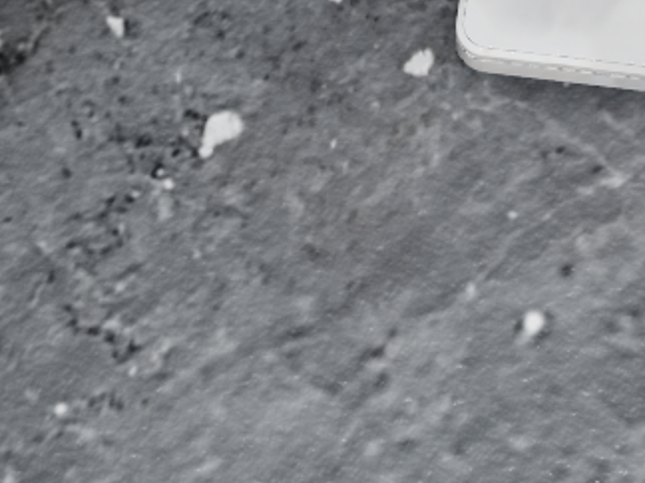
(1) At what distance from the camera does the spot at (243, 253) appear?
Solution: 24.4 inches
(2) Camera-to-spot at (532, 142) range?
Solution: 24.5 inches
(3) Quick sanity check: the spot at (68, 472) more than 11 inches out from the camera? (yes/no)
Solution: yes
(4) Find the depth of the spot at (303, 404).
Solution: 23.9 inches
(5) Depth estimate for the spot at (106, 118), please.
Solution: 24.9 inches
